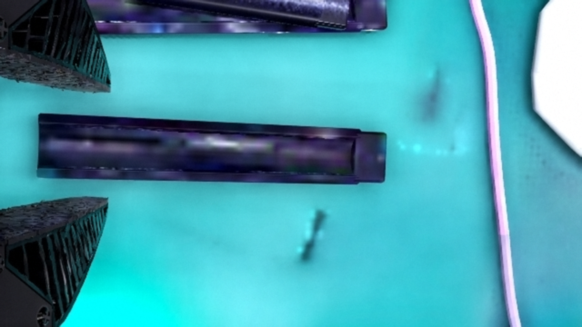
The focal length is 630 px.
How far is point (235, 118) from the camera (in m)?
0.243
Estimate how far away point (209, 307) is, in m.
0.243
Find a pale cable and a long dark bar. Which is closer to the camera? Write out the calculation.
Pale cable: pixel (501, 210), depth: about 27.5 cm
Long dark bar: pixel (361, 155), depth: about 25.0 cm
Depths: 25.0 < 27.5
Closer: long dark bar
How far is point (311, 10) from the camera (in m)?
0.234
